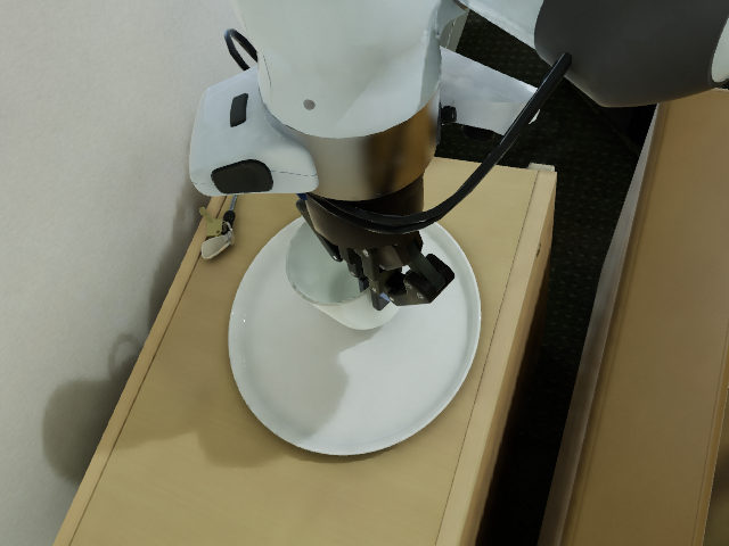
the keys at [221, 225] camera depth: 62.7 cm.
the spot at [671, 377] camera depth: 47.3 cm.
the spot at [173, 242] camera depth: 74.5 cm.
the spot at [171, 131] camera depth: 69.7 cm.
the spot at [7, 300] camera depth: 54.6 cm.
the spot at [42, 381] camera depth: 60.3 cm.
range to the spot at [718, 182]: 51.7 cm.
